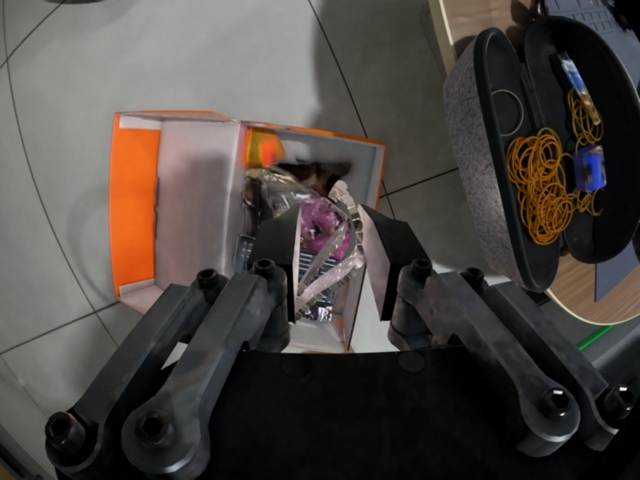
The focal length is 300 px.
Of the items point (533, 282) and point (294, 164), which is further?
point (294, 164)

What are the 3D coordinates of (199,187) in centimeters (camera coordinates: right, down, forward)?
(-15.1, -6.6, 35.8)

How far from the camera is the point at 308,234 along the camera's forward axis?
1.386ft

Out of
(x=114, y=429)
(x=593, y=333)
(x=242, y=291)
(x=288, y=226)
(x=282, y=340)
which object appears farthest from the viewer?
(x=593, y=333)

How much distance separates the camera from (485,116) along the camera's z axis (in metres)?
0.119

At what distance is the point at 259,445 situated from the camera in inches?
1.31

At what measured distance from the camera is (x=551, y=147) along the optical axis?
0.153 m

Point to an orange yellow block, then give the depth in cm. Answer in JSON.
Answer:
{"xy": [267, 142], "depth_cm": 36.7}

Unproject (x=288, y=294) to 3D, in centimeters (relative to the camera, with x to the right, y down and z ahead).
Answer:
(-0.8, 1.5, 8.1)

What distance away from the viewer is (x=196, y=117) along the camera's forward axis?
1.014 ft

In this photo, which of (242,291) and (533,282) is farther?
(533,282)

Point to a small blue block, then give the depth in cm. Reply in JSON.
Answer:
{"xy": [587, 166], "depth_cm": 13.9}

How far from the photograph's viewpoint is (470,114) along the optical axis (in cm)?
12.7

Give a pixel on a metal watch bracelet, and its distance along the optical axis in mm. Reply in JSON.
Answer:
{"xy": [352, 265], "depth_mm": 127}

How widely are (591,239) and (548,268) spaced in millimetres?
45

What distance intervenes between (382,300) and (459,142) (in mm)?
105

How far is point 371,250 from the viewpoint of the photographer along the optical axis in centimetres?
10.3

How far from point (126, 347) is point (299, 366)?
0.092 ft

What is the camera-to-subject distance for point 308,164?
0.424 m

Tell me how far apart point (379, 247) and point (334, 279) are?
46 mm
